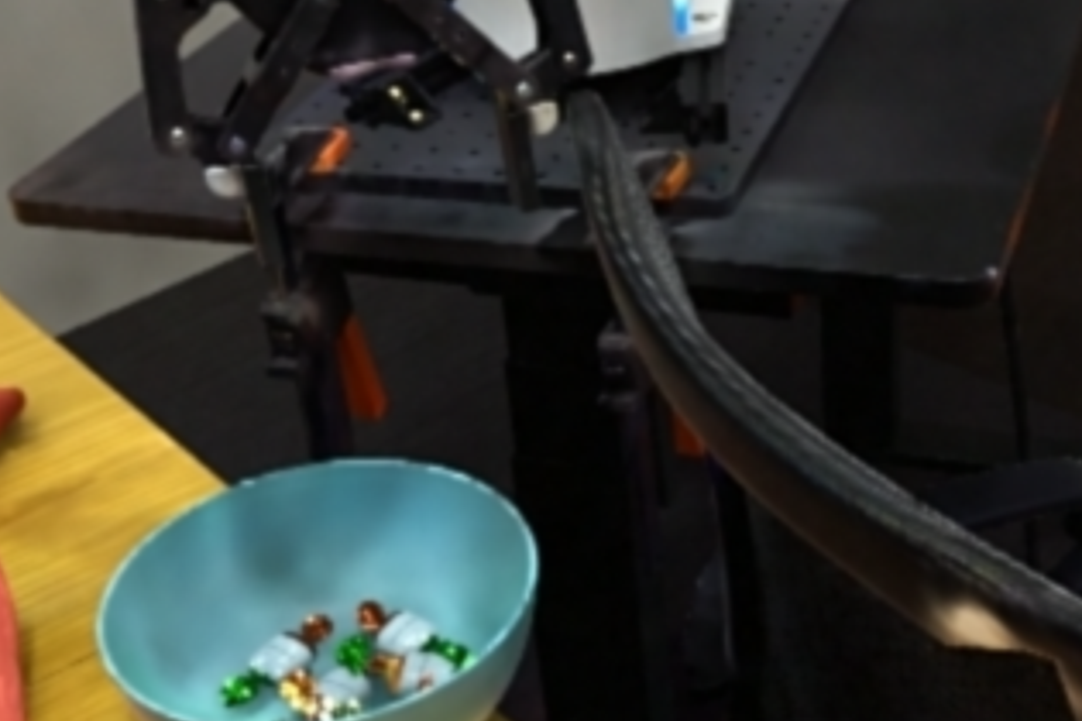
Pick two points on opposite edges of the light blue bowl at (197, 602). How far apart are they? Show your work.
Physical size ~ 17.1 cm
Edges: (97, 630), (528, 630)
Apparent size = 528 - 97 = 431 px
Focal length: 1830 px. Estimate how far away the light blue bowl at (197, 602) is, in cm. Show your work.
Distance = focal length * physical size / apparent size = 1830 * 17.1 / 431 = 72.6 cm
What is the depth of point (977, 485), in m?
1.124
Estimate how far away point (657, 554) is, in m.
1.082
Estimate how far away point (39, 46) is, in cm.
238.2
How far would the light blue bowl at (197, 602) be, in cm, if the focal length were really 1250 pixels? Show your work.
Distance = focal length * physical size / apparent size = 1250 * 17.1 / 431 = 49.6 cm
